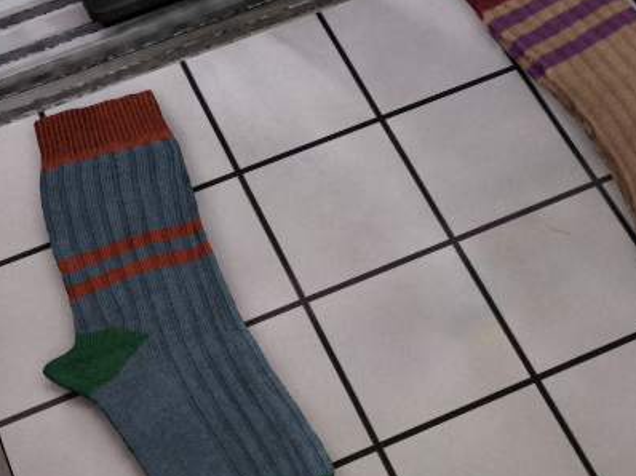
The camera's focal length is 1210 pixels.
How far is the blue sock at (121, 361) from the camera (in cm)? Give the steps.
Actual size: about 10.0 cm
Edge pixels: (59, 386), (223, 322)
Apparent size = sqrt((223 - 59)^2 + (386 - 322)^2) = 176 px
Depth = focal length * actual size / apparent size = 1210 * 10.0 / 176 = 68.8 cm
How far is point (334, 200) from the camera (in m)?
0.75
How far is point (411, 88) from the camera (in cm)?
78.8
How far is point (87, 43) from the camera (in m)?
0.82
